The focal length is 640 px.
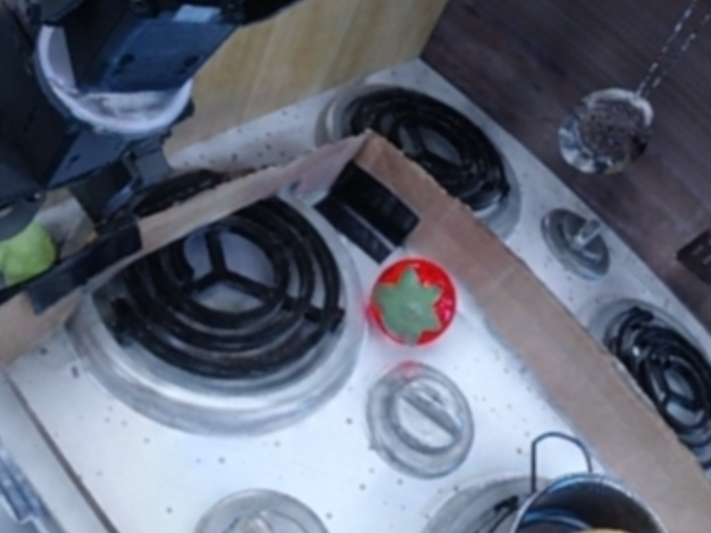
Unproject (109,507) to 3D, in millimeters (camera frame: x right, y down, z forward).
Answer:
(-84, 85, 201)

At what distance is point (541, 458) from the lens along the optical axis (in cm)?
29.0

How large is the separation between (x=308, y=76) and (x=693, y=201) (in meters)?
0.259

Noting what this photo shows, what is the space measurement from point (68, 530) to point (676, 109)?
0.395m

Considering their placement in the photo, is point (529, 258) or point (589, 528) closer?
point (589, 528)

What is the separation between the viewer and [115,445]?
21.6 centimetres

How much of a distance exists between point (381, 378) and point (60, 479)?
0.455ft

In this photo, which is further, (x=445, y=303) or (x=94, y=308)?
(x=445, y=303)

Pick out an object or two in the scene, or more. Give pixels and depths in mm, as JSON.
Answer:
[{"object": "silver skimmer", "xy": [635, 151], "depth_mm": 336}]

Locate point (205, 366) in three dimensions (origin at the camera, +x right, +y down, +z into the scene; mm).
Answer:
(-55, 37, 231)

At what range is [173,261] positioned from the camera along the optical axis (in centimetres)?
25.5

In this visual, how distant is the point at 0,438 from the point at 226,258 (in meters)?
0.125

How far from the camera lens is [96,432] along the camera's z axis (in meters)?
0.215

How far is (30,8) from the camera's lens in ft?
0.368

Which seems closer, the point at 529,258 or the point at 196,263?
the point at 196,263

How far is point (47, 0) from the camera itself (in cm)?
11.0

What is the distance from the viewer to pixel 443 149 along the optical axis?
15.60 inches

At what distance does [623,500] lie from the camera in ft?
0.780
